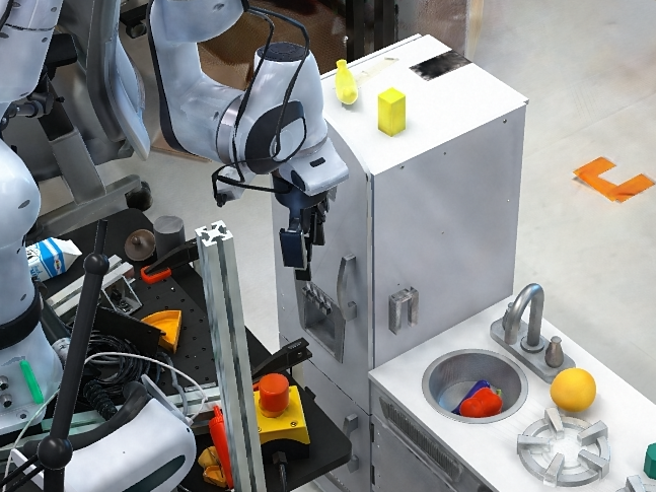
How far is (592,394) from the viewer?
2.303 meters

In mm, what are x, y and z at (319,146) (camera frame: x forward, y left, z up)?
(2019, 11, 131)

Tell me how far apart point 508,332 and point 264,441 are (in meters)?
0.558

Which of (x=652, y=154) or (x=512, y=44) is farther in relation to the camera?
(x=512, y=44)

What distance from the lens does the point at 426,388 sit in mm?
2376

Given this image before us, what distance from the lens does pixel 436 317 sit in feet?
8.016

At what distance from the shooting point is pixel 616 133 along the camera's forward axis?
143.82 inches

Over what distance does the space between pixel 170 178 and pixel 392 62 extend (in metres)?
1.257

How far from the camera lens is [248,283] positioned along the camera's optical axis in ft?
10.716

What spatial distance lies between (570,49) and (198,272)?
1.989 m

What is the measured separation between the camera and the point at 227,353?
64.25 inches

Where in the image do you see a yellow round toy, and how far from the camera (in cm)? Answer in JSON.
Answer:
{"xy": [570, 398], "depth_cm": 229.3}

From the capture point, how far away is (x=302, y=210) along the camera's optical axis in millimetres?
2075

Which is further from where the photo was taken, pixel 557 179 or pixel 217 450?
pixel 557 179

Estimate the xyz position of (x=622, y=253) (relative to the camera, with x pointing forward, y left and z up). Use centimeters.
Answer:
(331.4, -62.9, -1.5)

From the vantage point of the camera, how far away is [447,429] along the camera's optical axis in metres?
2.310

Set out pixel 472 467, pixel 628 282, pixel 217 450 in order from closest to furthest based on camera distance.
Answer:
pixel 217 450 < pixel 472 467 < pixel 628 282

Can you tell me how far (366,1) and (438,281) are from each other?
142.7 cm

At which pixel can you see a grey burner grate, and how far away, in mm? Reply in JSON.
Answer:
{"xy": [547, 460], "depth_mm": 2252}
